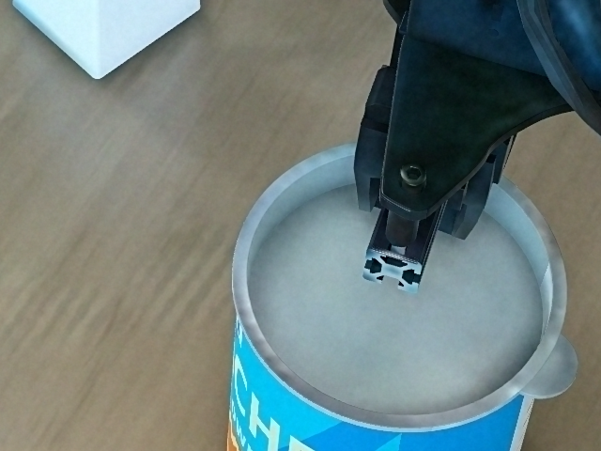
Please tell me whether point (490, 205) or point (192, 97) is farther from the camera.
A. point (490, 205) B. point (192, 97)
B.
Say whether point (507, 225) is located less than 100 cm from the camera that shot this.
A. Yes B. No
A.
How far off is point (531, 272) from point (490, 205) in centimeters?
1.6 cm
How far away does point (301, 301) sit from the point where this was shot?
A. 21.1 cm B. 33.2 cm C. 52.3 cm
C.
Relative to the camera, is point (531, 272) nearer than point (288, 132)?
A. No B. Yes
B.
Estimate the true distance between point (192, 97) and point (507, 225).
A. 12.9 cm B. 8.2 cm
A.
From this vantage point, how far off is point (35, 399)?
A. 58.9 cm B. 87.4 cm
A.
